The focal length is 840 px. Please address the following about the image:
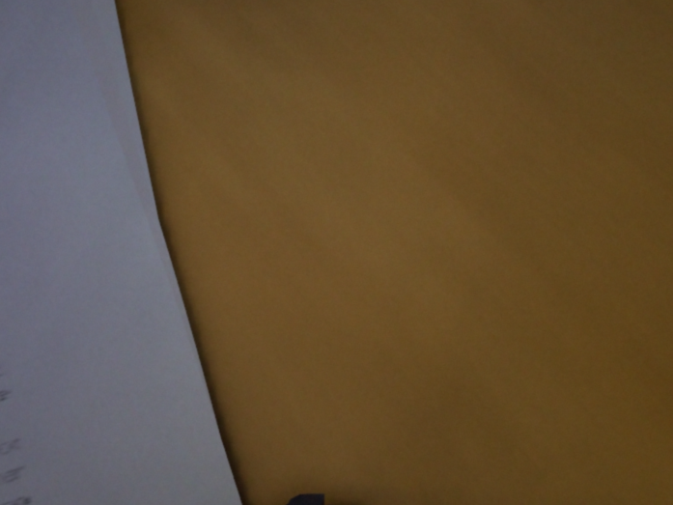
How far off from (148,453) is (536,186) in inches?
3.44

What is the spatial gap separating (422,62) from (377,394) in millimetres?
81

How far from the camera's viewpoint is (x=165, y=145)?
166 mm

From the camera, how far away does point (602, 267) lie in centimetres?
15.1

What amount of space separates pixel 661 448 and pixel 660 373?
0.044ft

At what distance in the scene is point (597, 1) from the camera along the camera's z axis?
197mm

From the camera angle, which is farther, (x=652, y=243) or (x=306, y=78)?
(x=306, y=78)

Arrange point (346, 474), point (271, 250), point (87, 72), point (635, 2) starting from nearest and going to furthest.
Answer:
point (346, 474), point (271, 250), point (87, 72), point (635, 2)

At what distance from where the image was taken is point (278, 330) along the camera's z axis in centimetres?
14.2

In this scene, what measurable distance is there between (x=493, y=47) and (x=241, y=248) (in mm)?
77

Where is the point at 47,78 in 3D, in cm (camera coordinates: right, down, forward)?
(-6.0, -3.6, 17.3)

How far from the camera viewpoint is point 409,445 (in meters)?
0.131

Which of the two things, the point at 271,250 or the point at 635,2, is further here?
the point at 635,2

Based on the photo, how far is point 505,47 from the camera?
18.6cm

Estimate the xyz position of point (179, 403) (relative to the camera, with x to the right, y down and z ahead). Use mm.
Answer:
(-25, 24, 131)

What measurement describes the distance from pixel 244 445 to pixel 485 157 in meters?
0.075

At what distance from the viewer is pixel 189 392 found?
0.132 meters

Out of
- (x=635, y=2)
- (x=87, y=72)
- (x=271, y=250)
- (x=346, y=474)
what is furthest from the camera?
(x=635, y=2)

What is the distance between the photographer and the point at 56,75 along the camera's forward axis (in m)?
0.174

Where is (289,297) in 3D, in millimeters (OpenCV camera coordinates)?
(-8, 8, 146)

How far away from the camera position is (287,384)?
13.6 cm

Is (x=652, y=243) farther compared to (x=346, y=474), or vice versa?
(x=652, y=243)
